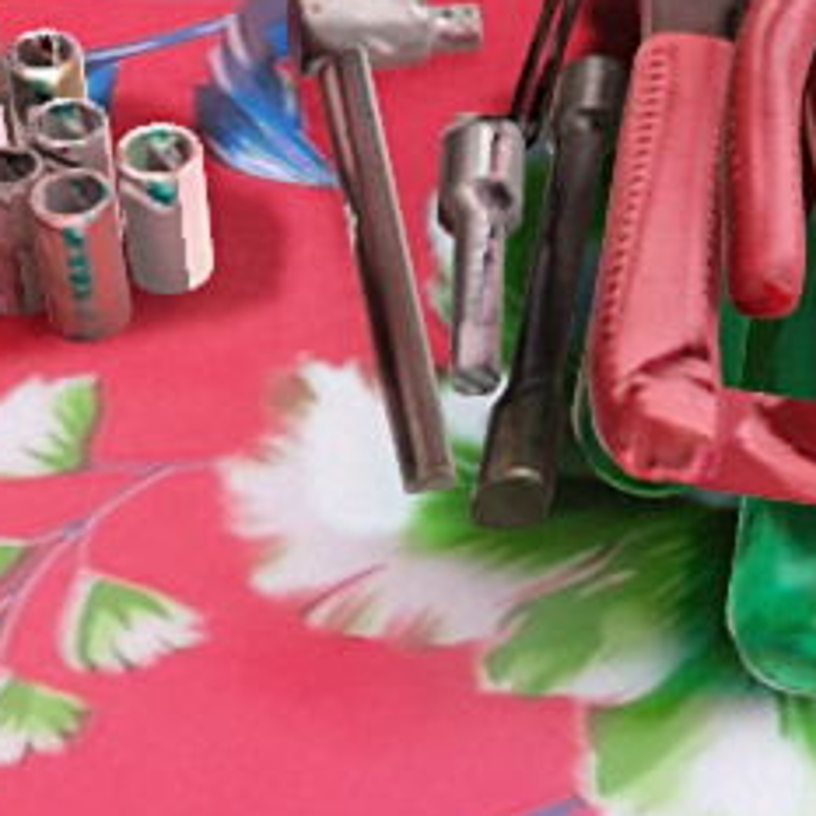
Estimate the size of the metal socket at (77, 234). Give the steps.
Real size ≈ 2.7 cm
Edges: (66, 168), (95, 343)
Size in the image = √((95 - 66)² + (343 - 168)²) = 177 px
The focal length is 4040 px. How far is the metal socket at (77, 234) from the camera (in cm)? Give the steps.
Distance from the camera = focal length × real size / size in the image = 4040 × 2.7 / 177 = 61.6 cm
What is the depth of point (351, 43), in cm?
64.4
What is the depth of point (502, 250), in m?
0.61
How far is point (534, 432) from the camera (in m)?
0.58
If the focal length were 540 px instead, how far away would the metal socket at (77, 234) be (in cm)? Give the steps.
Distance from the camera = focal length × real size / size in the image = 540 × 2.7 / 177 = 8.2 cm
